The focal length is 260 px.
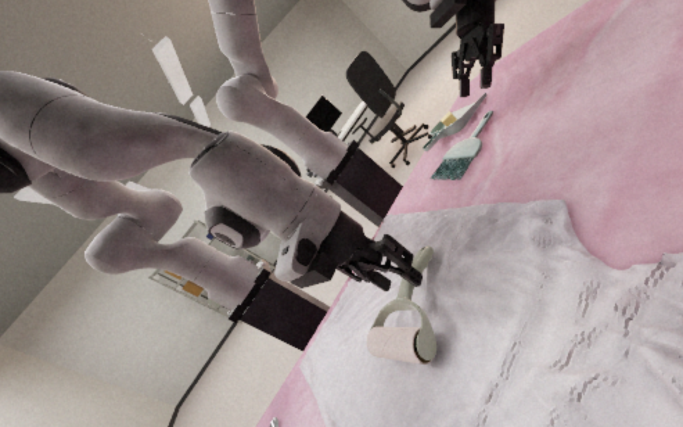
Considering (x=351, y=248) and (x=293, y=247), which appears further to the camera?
(x=351, y=248)

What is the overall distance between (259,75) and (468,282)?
0.802 m

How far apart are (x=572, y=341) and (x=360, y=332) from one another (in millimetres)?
346

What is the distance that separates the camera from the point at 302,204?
1.077ft

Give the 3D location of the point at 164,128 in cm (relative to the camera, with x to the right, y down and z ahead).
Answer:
(-26.2, -12.5, 42.1)

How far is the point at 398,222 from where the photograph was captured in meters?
0.649

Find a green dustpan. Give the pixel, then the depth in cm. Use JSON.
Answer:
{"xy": [444, 132], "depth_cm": 71.8}

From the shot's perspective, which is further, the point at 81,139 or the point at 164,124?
the point at 164,124

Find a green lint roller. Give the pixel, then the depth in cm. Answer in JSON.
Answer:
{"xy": [420, 351], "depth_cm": 31.2}

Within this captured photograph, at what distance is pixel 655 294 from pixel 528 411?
5.58 inches

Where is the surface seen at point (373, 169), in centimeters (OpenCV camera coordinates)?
(11.6, -14.2, 89.4)

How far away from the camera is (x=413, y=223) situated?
23.13 inches

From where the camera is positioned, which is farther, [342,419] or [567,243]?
[342,419]

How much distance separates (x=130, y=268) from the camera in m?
0.703

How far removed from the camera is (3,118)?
0.362 meters

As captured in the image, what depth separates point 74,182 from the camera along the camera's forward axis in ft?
1.864

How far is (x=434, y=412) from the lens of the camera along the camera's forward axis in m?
0.283

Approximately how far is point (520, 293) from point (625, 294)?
90mm

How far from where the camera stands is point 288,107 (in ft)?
2.747
